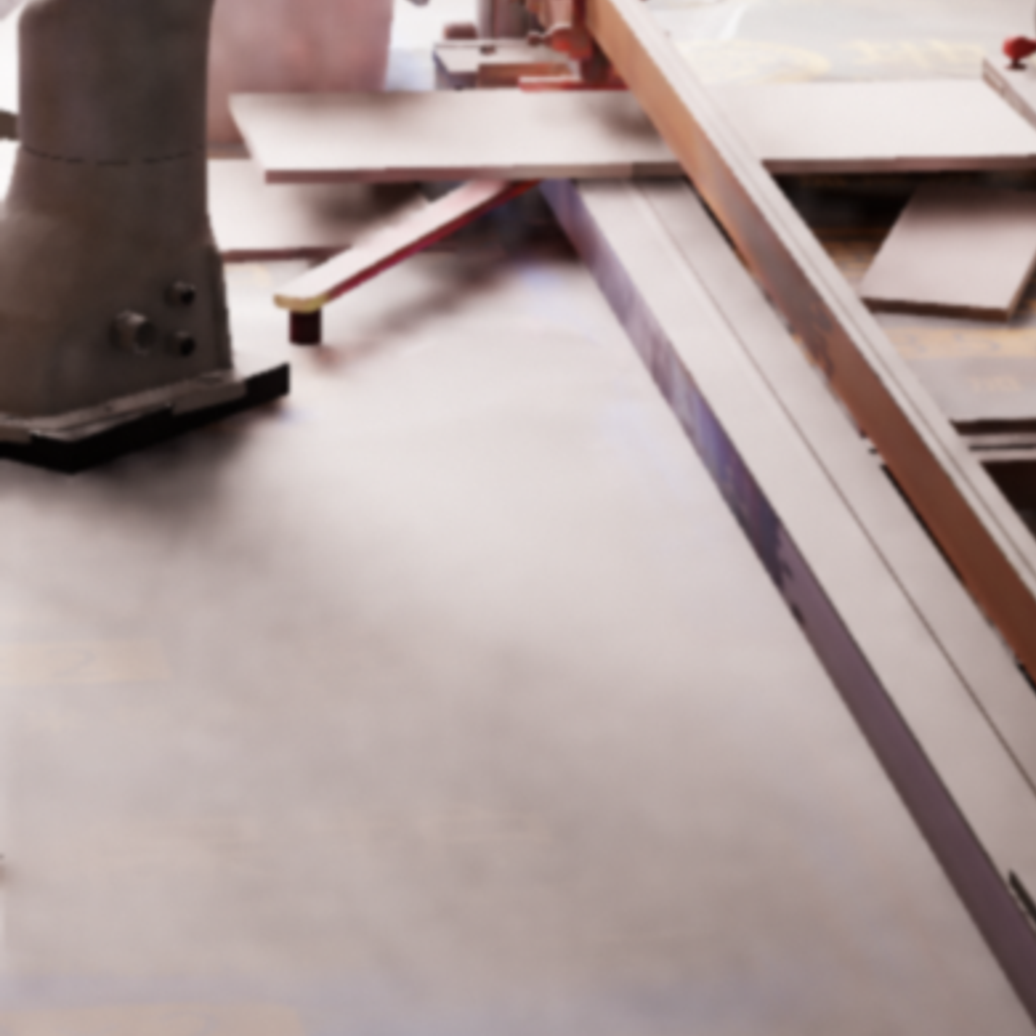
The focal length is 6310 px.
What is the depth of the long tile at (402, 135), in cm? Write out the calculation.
Physical span ~ 23.9 cm
Edge pixels: (244, 139), (608, 132)
Span in the image = sqrt((608 - 244)**2 + (139 - 132)**2) = 364 px
Distance = focal length * physical span / span in the image = 6310 * 23.9 / 364 = 414.3 cm
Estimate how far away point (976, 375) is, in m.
3.828
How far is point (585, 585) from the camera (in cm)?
342.5
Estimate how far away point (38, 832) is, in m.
3.043
